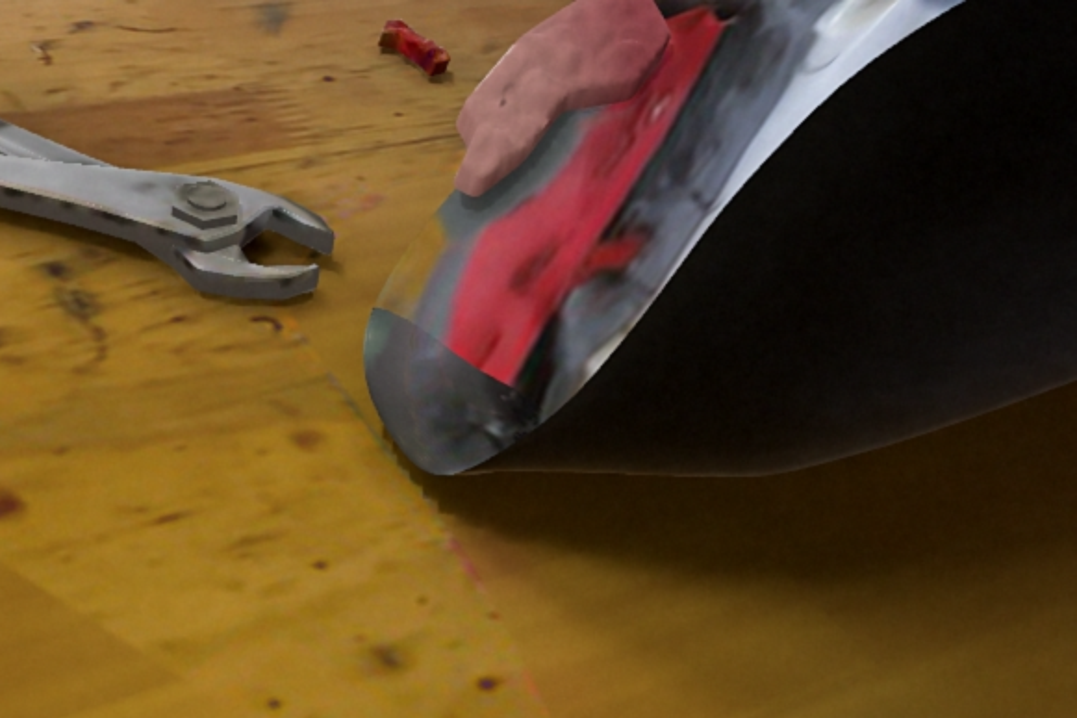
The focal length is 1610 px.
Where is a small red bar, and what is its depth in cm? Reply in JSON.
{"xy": [399, 32], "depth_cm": 42.1}
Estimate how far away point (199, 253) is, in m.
0.329
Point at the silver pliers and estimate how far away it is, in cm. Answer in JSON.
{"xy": [147, 214], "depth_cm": 33.1}
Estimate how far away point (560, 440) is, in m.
0.262
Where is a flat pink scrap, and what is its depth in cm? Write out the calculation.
Position in the image: (571, 56)
Edge pixels: (463, 138), (659, 12)
Apparent span = sqrt((659 - 463)^2 + (138 - 12)^2) = 233 px
Physical span ≈ 5.0 cm
Depth = focal length * physical span / apparent span = 1610 * 5.0 / 233 = 34.5 cm
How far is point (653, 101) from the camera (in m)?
0.324
